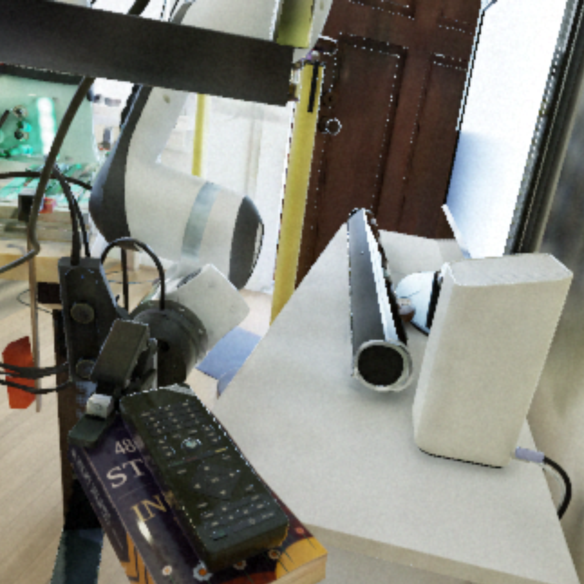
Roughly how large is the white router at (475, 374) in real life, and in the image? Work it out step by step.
Actual span: about 22.2 cm
Opposite edges: (447, 459), (515, 255)
Span in pixels = sqrt((515 - 447)^2 + (459 - 255)^2) = 215 px
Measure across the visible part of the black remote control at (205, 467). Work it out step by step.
Actual span: about 5.6 cm
Opposite edges: (162, 491), (238, 450)
Span in pixels = sqrt((238 - 162)^2 + (491 - 450)^2) = 86 px
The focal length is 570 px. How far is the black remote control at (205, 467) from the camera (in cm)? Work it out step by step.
Depth = focal length * actual span / span in pixels = 570 * 5.6 / 86 = 37.1 cm
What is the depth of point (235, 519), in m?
0.338
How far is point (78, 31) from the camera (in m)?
0.197
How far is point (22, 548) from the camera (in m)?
1.181
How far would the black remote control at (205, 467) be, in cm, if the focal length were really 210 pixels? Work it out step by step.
Depth = focal length * actual span / span in pixels = 210 * 5.6 / 86 = 13.7 cm
